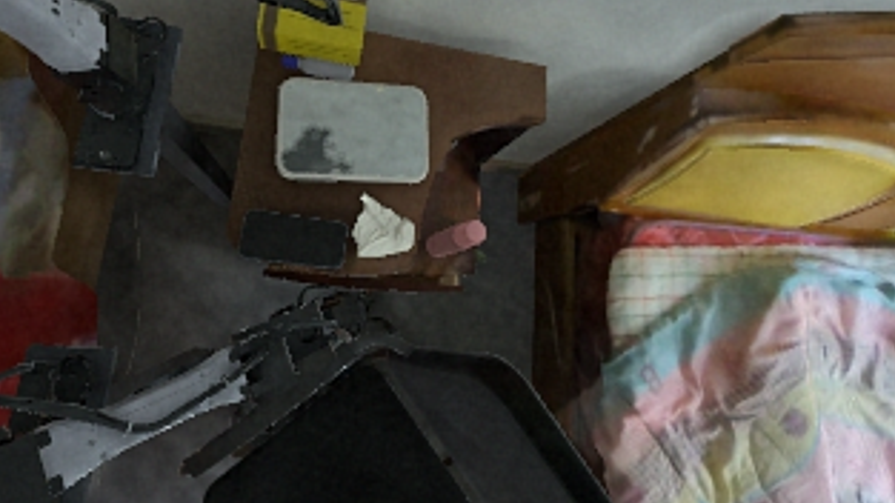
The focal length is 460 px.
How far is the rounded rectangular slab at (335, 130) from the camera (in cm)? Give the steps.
Actual span ≈ 22.5 cm
Edge pixels: (278, 130), (428, 130)
Span in the image = 428 − 278 = 150 px
Distance from the camera = focal length × actual span ÷ span in the image = 460 × 22.5 ÷ 150 = 69.0 cm
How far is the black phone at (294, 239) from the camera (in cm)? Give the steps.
Actual span ≈ 14.5 cm
Edge pixels: (240, 232), (345, 247)
Span in the image = √((345 − 240)² + (247 − 232)²) = 106 px
Distance from the camera = focal length × actual span ÷ span in the image = 460 × 14.5 ÷ 106 = 62.9 cm
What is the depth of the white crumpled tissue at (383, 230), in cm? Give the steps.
Actual span ≈ 9.2 cm
Edge pixels: (354, 224), (414, 238)
Span in the image = √((414 − 354)² + (238 − 224)²) = 62 px
Distance from the camera = focal length × actual span ÷ span in the image = 460 × 9.2 ÷ 62 = 68.3 cm
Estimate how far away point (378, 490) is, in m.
0.933
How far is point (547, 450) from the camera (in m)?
0.538
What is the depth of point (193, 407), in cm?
51.5
